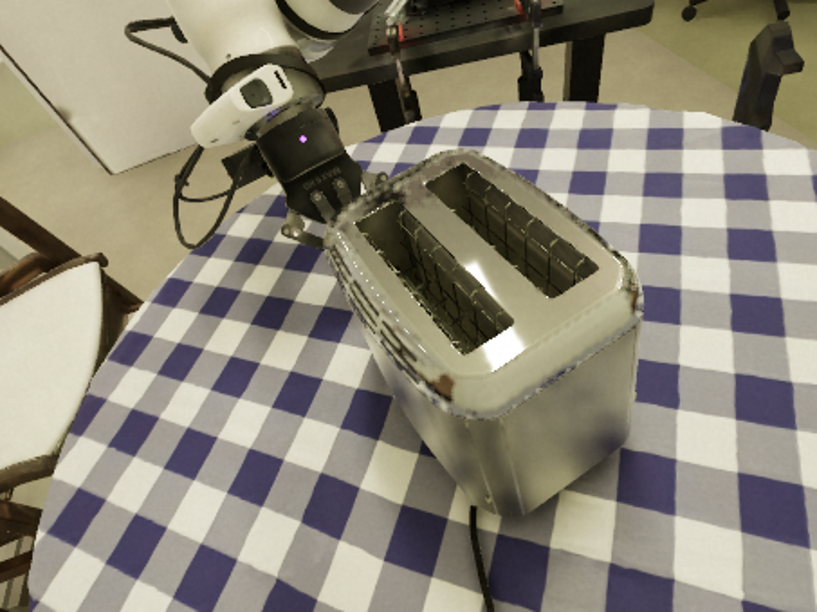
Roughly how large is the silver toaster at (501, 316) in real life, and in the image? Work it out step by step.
True size ≈ 25.4 cm
Endpoints: (399, 173), (602, 458)
Apparent size = √((602 − 399)² + (458 − 173)²) = 350 px
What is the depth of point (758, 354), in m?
0.411
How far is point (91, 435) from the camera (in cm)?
51.3
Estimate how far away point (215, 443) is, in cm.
47.3
